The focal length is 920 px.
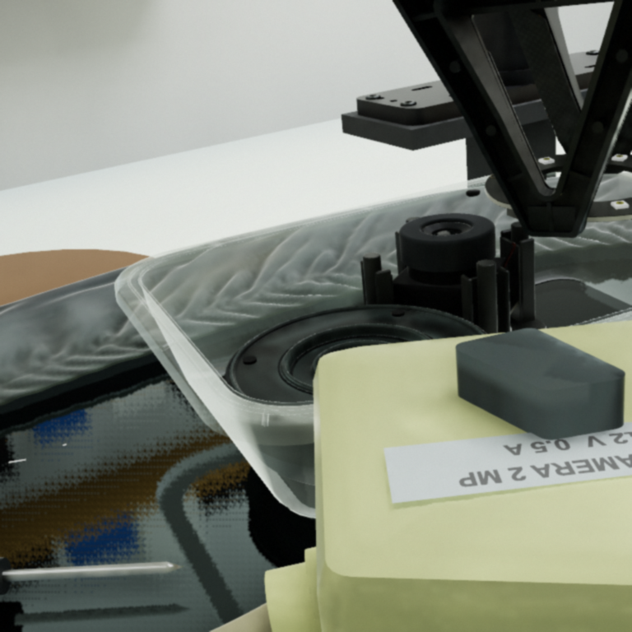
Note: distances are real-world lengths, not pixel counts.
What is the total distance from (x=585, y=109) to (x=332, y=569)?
137 millimetres

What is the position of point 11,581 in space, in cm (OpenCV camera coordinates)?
(-6.8, 5.9, 20.4)

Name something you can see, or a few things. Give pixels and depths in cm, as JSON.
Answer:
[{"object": "screwdriver", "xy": [54, 573], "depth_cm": 20.3}]

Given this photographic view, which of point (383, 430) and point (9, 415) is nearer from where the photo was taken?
point (383, 430)

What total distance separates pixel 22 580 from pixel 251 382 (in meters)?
0.074

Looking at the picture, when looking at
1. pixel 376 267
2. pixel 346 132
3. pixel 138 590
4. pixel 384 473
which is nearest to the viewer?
pixel 384 473

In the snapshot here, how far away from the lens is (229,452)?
25.6cm

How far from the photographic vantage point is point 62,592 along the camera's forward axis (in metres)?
0.207

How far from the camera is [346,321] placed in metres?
0.272

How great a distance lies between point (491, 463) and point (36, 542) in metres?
0.138

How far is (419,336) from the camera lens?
0.840 ft

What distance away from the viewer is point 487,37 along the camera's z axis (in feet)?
1.853

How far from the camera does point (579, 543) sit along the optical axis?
114 mm

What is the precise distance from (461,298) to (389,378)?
0.402 ft

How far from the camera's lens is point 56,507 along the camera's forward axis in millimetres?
240

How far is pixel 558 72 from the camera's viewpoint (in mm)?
272

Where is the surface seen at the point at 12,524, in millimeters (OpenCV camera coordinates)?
(-77, 53, 234)

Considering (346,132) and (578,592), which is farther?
(346,132)
